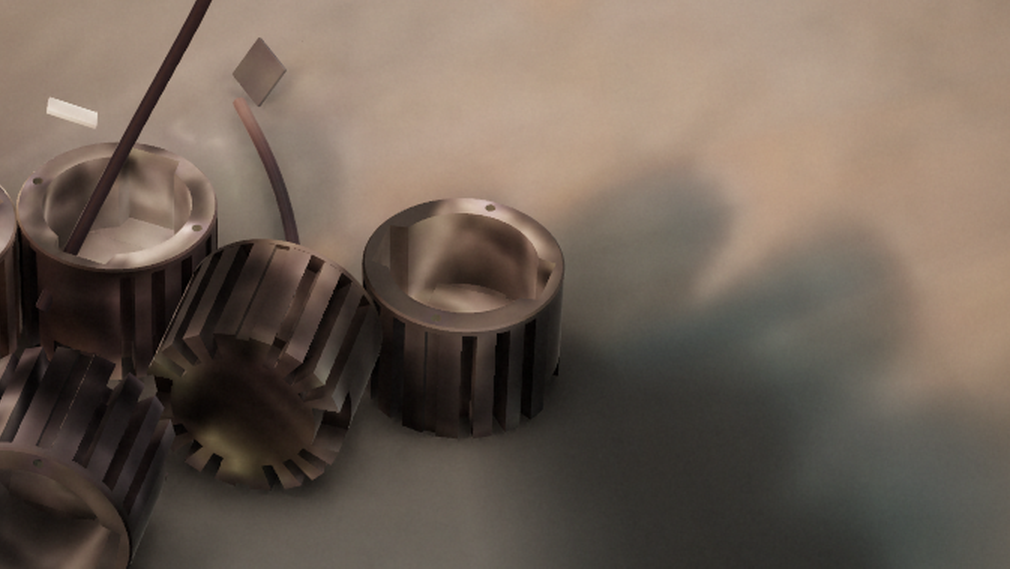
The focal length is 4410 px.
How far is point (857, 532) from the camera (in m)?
1.089
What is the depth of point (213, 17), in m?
1.236
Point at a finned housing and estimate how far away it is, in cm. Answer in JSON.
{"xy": [275, 352], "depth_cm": 107.0}
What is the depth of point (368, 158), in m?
1.191
